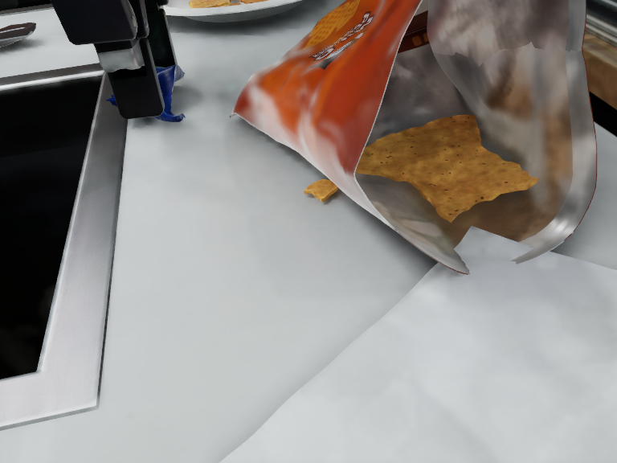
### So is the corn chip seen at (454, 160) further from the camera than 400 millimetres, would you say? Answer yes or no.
No.

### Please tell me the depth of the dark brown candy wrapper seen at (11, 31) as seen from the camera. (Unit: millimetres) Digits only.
425

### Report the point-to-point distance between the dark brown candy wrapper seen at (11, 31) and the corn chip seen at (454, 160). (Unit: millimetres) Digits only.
353

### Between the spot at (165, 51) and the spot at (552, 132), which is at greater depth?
spot at (165, 51)

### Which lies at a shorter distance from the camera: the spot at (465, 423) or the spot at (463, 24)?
spot at (465, 423)

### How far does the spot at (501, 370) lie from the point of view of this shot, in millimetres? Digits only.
146

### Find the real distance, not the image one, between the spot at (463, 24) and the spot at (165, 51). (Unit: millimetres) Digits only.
175

